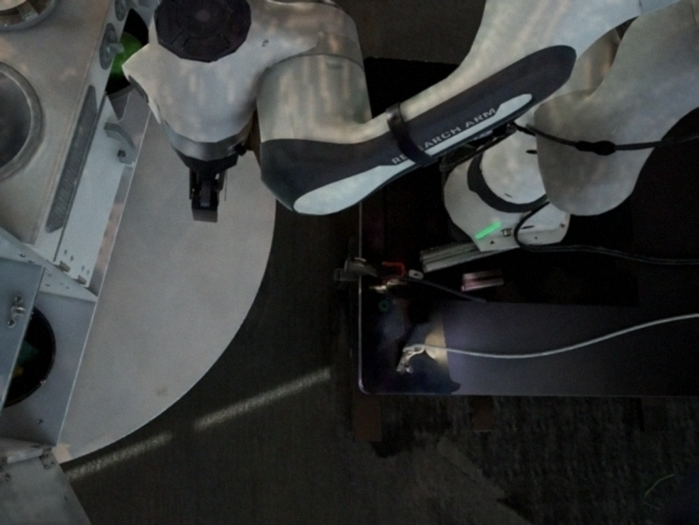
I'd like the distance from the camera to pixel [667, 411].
The depth is 1952 millimetres.

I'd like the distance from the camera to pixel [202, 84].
The depth is 476 millimetres.

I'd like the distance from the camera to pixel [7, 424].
The depth is 1010 millimetres.

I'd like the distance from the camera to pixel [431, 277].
The depth is 1072 millimetres.

